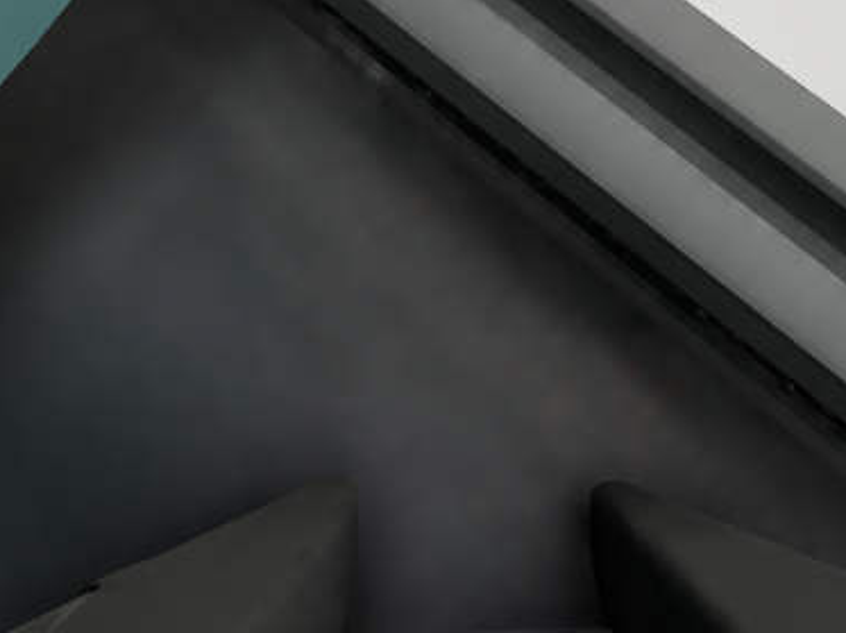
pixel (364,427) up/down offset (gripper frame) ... 0.2 in up
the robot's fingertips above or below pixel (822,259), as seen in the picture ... Below
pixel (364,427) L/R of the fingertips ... Left
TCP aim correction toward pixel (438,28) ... 0.1 in to the left / 1.7 in up
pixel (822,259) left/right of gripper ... Right
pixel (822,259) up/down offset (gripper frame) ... 1.0 in up
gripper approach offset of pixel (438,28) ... 0.5 in
